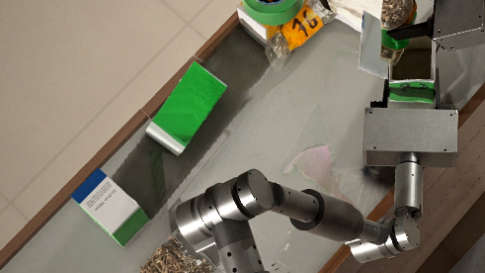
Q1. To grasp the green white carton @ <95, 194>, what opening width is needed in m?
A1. 0.06 metres.

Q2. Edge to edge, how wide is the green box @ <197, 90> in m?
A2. 0.07 metres.

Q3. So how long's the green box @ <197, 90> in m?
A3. 0.14 metres.

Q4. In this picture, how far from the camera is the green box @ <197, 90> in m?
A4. 2.36 metres.

